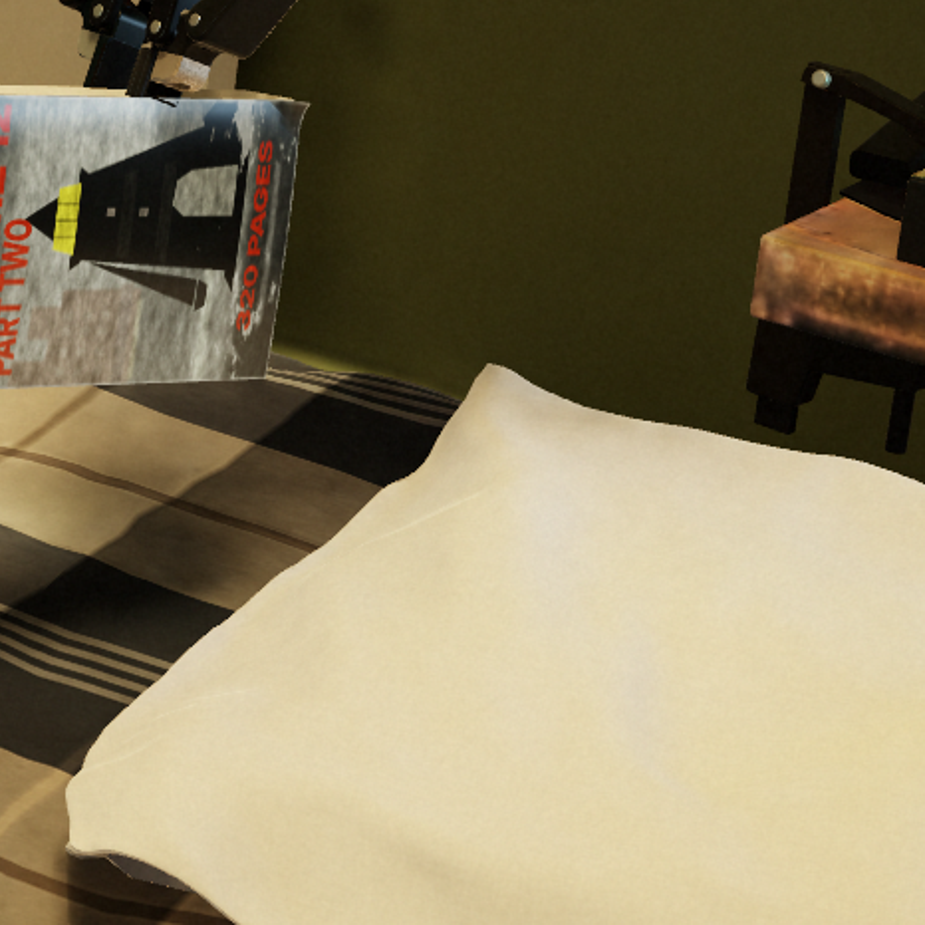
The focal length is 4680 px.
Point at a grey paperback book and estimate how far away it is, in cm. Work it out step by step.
Pixel: (185, 231)
Opposite edges: (86, 384), (92, 89)
Apparent size = sqrt((92 - 86)^2 + (384 - 89)^2) = 295 px
Actual size: about 10.9 cm
Distance = focal length * actual size / apparent size = 4680 * 10.9 / 295 = 172.9 cm
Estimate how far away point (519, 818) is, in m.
1.522
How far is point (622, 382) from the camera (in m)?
3.592
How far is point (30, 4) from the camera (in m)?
3.572
